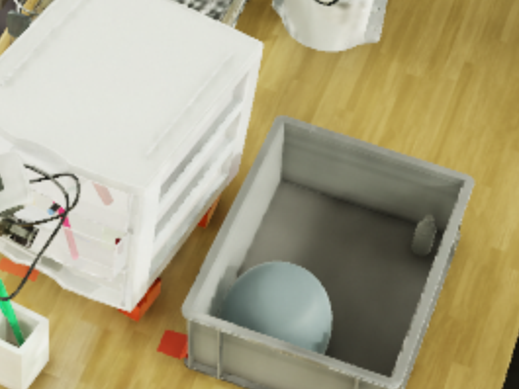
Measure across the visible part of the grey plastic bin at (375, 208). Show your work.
Real size ~ 30.6 cm
Opposite edges: (217, 233), (434, 309)
Apparent size = sqrt((434 - 217)**2 + (309 - 233)**2) = 230 px
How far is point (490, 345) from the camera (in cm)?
207.5
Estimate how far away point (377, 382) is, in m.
1.88
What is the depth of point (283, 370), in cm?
195.7
